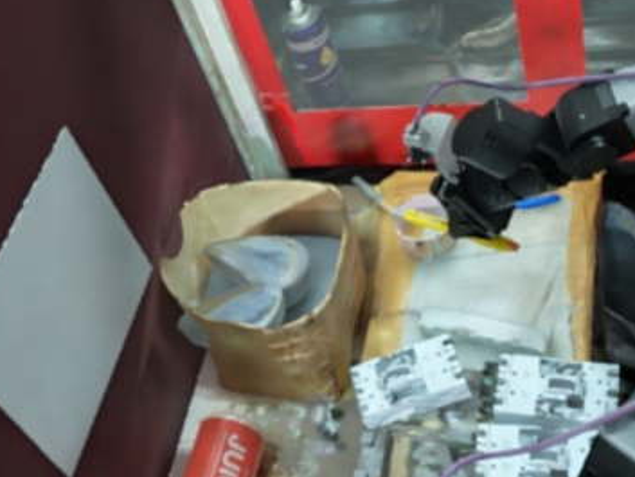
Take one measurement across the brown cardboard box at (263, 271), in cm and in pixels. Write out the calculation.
True span ≈ 29.8 cm
Endpoints: (244, 394), (278, 180)
Apparent span = √((278 - 244)² + (394 - 180)²) = 217 px
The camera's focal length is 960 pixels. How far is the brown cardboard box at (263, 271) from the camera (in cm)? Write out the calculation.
Distance from the camera = focal length × true span / apparent span = 960 × 29.8 / 217 = 131.8 cm
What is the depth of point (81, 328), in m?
1.106
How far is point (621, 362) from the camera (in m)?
1.755
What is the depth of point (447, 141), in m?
1.078
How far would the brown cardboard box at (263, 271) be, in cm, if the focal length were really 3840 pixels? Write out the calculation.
Distance from the camera = focal length × true span / apparent span = 3840 × 29.8 / 217 = 527.3 cm
